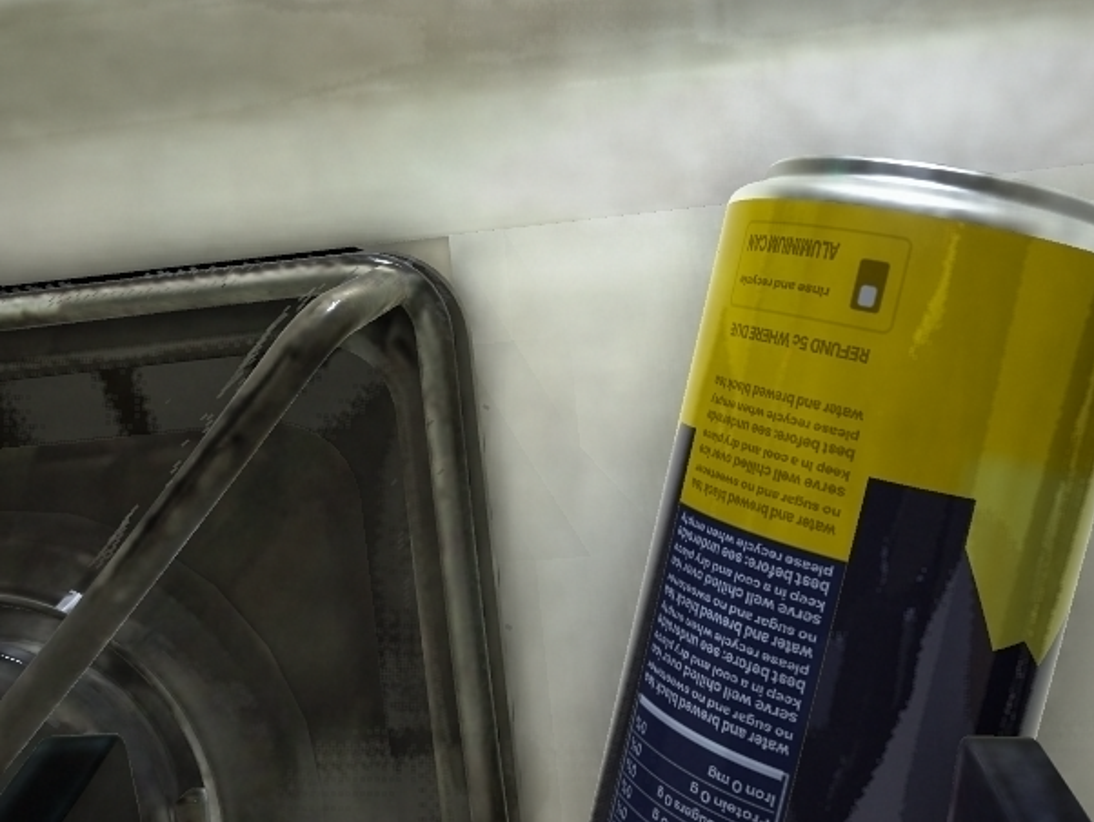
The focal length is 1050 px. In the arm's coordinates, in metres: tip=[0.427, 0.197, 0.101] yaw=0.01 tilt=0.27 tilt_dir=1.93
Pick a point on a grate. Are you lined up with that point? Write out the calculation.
Grate: pixel (71, 651)
Going straight down, the gripper lands at: (596, 590)
Error right in the image ≈ -0.075 m
Error up in the image ≈ -0.003 m
Image right, in the arm's axes = (cos(yaw), sin(yaw)) = (cos(0.01), sin(0.01)) = (1.000, 0.010)
Image up, in the arm's axes = (-sin(yaw), cos(yaw)) = (-0.010, 1.000)
Move = error right × image right + error up × image up = -0.075 × (1.000, 0.010) + (-0.003) × (-0.010, 1.000) = (-0.075, -0.004) m
Goal = tip + move = (0.427, 0.197) + (-0.075, -0.004) = (0.352, 0.193) m
Length of the move = √((-0.075)² + (-0.004)²) = 0.075 m
Lined up (within 0.02 m)? 0.075 ≥ 0.02, so no
